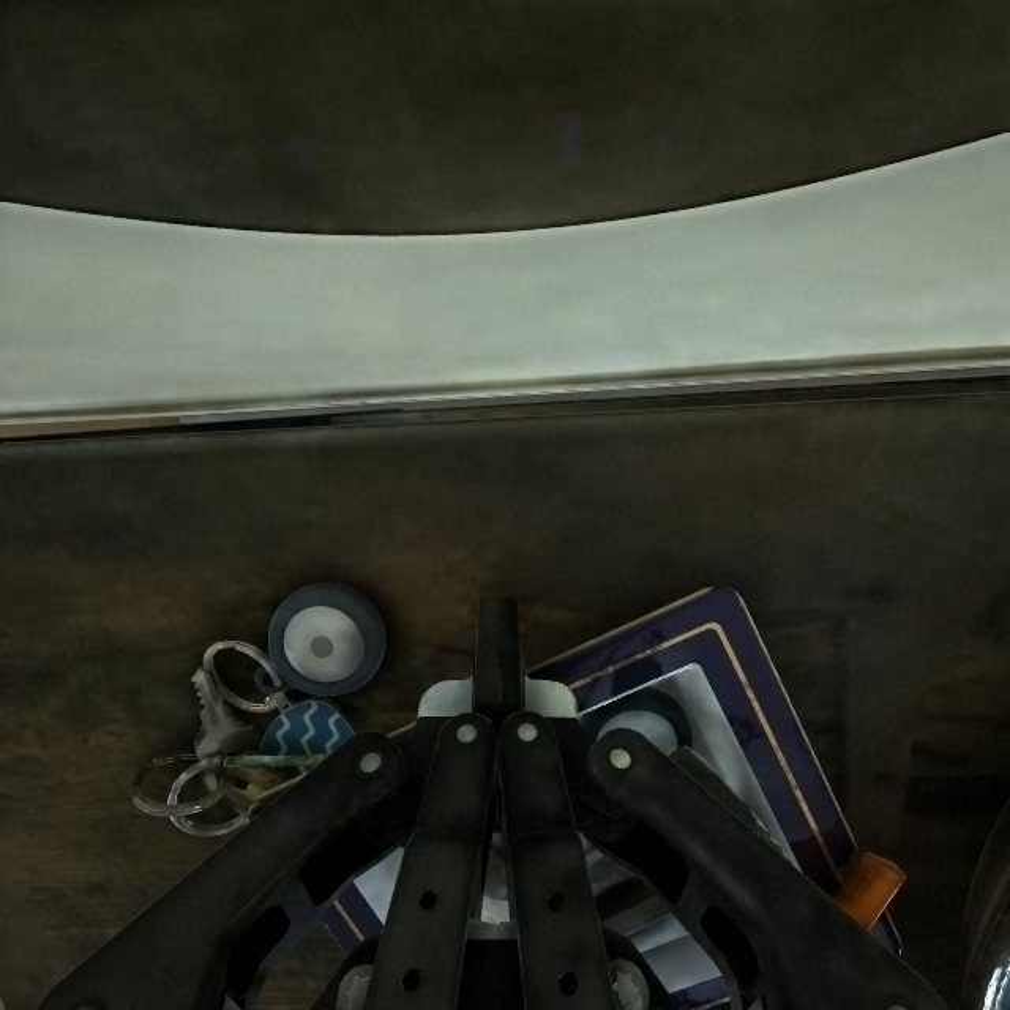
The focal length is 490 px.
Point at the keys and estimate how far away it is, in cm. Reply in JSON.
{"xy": [242, 781], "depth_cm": 18.0}
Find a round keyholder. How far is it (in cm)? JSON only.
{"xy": [324, 652], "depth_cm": 15.6}
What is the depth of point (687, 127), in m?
0.261
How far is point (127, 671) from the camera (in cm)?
17.5
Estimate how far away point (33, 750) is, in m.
0.184
